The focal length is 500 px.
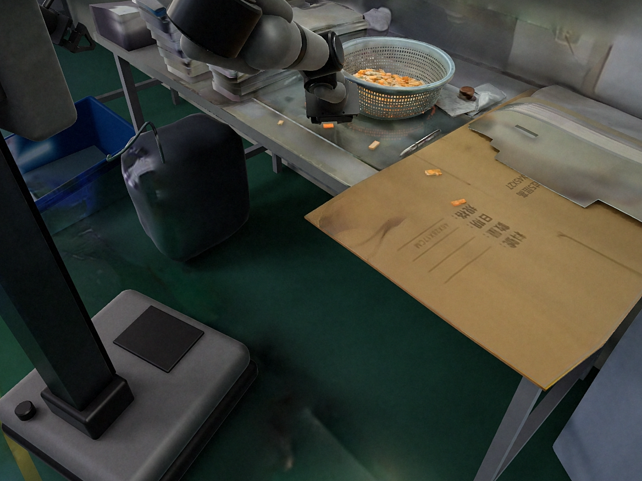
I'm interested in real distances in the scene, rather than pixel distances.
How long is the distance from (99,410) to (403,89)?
0.965 meters

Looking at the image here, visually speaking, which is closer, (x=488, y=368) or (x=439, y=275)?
(x=439, y=275)

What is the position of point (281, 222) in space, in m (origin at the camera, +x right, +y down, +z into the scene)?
(-0.160, -0.075, 2.043)

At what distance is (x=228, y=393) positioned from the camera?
1.359 m

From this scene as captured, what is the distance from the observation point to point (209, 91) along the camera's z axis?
1.202 metres

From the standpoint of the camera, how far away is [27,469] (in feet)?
4.302

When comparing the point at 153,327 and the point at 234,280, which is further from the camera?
the point at 234,280

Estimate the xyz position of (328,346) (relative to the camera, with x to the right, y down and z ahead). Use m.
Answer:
(0.023, 0.335, 1.594)

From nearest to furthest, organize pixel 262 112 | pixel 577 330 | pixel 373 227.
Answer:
pixel 577 330 < pixel 373 227 < pixel 262 112

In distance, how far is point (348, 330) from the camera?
1640 millimetres

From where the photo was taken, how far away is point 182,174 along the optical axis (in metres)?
1.572

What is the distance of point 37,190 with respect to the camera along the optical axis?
211.5cm

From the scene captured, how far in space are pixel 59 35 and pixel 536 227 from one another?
1.062 meters

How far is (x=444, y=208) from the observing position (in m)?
0.856

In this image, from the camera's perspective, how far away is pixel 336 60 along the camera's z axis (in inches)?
30.93

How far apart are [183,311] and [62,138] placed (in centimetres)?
115.0

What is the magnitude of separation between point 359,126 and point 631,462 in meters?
0.914

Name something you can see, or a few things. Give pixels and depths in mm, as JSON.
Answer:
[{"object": "light blue plastic colander", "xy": [427, 88], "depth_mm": 1006}, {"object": "brown cardboard sheet", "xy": [506, 262], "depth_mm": 761}]
